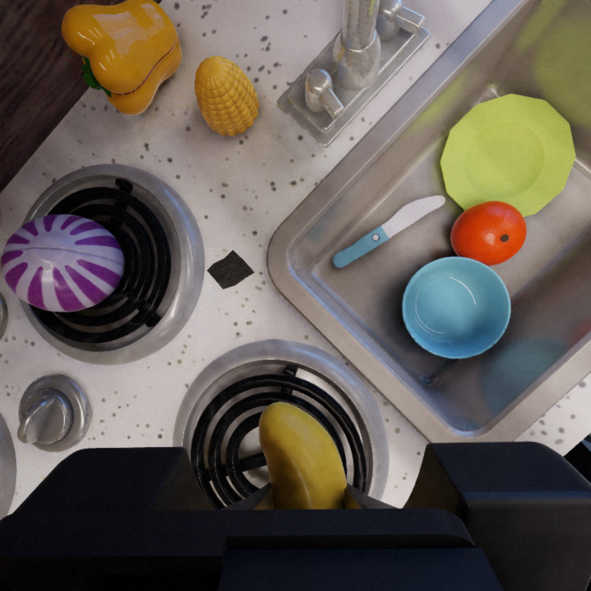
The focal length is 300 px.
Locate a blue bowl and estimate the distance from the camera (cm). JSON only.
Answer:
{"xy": [453, 304], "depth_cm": 25.0}

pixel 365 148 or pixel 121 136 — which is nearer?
pixel 365 148

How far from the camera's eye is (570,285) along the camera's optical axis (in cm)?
21.2

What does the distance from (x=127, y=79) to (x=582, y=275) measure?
32.1 cm

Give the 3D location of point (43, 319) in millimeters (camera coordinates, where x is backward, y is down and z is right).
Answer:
(-195, 16, -166)

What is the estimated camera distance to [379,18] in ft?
0.549

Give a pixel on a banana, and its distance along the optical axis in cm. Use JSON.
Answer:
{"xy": [294, 442], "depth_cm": 12.0}

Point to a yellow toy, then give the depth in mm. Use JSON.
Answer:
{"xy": [126, 41], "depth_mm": 163}

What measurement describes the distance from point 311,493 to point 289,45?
0.255m

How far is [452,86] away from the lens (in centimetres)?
18.8

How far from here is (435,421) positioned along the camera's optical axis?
177mm

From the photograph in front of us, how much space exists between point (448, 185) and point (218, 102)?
0.617 ft

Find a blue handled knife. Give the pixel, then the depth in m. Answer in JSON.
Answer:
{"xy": [402, 222], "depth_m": 0.256}

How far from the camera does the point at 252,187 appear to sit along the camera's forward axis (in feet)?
0.646

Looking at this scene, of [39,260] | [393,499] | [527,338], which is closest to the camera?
[39,260]

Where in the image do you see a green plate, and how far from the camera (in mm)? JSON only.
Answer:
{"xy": [528, 159], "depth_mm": 241}

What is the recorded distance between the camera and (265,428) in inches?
4.90

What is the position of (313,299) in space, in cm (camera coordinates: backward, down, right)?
(-18.7, 0.3, 1.1)

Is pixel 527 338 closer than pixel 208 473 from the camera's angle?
No

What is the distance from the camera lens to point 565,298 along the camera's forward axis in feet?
0.677

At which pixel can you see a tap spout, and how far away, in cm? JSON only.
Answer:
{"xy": [363, 16], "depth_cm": 14.1}

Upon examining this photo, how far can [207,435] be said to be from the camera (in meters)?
0.194

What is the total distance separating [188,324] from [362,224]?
17.0 cm
